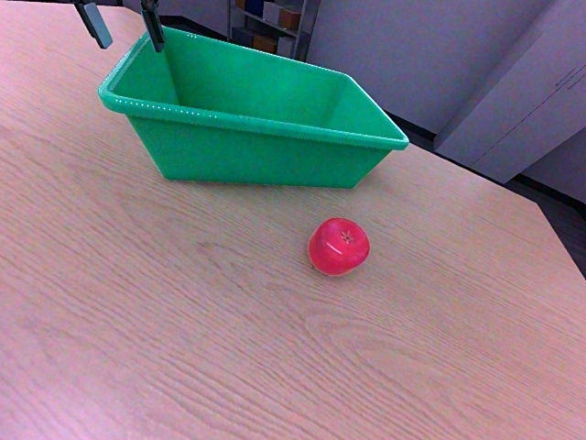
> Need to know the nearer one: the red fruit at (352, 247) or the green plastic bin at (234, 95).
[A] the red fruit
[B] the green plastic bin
A
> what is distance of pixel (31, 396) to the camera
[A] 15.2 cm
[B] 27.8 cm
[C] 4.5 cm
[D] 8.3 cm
A
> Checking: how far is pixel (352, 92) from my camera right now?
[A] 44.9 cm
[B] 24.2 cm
A
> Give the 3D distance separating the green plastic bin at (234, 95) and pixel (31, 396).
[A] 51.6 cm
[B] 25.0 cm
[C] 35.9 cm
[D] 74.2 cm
A
